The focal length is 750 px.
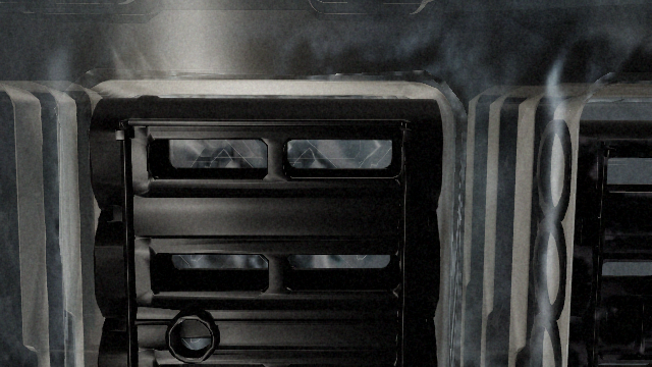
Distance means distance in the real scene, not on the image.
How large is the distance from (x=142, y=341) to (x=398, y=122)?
6.3 cm

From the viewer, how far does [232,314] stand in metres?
0.141

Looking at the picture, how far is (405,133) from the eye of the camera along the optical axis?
0.429ft

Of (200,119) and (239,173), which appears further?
(239,173)

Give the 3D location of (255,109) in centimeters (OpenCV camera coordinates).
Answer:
(-1.3, -1.4, 13.9)

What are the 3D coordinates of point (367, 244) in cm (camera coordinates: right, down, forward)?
(0.8, 1.1, 13.9)

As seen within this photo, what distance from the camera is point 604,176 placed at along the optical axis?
149 mm

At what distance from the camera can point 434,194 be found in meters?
0.139

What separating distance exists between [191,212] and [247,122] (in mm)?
20

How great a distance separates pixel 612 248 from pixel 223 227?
0.260ft

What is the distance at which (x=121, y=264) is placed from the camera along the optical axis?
0.139 metres

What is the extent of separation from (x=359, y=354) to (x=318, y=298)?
0.014 m

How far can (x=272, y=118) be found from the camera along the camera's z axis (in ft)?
0.450

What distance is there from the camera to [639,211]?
152mm

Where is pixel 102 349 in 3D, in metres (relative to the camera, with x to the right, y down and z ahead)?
(-0.042, 0.031, 0.142)

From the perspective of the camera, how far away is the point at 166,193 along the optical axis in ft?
0.452

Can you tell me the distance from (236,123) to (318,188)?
0.019 metres

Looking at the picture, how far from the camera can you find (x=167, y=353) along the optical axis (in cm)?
14.2
